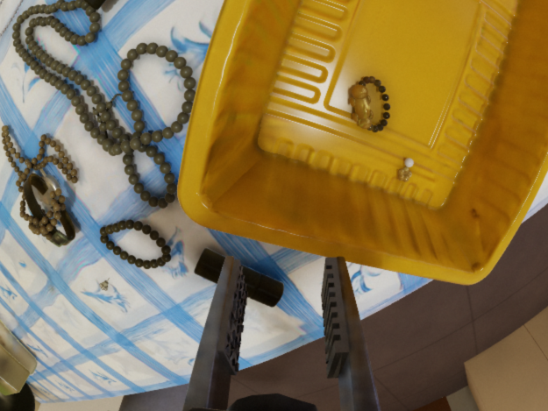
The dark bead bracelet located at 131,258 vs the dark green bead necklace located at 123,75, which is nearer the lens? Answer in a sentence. That's the dark green bead necklace.
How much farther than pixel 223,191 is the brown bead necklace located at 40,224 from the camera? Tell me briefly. Roughly 2.7 centimeters.
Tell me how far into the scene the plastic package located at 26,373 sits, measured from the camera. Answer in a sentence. The plastic package located at 26,373 sits about 30.5 centimeters away.
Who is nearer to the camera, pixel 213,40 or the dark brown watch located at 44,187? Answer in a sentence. It looks like pixel 213,40 is nearer.
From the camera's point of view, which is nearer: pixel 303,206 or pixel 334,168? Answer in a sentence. Pixel 303,206 is closer.
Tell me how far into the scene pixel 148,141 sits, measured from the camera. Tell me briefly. About 17.5 centimeters.
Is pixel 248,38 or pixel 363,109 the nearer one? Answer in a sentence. I'd say pixel 248,38.
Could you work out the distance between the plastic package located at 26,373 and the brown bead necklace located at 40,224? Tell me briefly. About 43.6 centimeters, straight-line.
